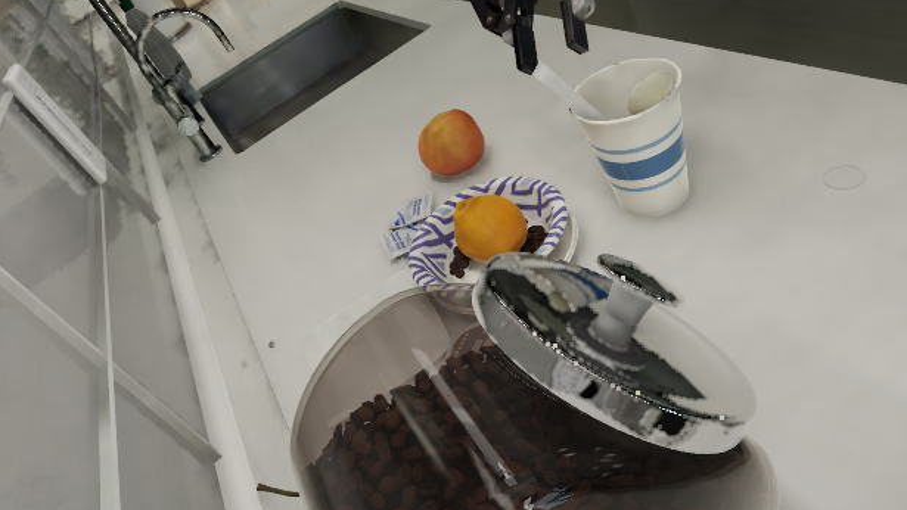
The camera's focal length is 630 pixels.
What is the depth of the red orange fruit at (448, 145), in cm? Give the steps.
Actual size ≈ 7.3 cm
Opposite edges: (423, 162), (477, 126)
Apparent size = √((477 - 423)² + (162 - 126)²) = 65 px
Depth = focal length × actual size / apparent size = 630 × 7.3 / 65 = 70.8 cm
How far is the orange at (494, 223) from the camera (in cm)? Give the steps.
Actual size ≈ 6.4 cm
Opposite edges: (454, 237), (523, 214)
Apparent size = √((523 - 454)² + (237 - 214)²) = 73 px
Depth = focal length × actual size / apparent size = 630 × 6.4 / 73 = 55.2 cm
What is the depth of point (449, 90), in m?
0.90
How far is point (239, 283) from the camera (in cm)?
74.4
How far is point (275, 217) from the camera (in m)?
0.83
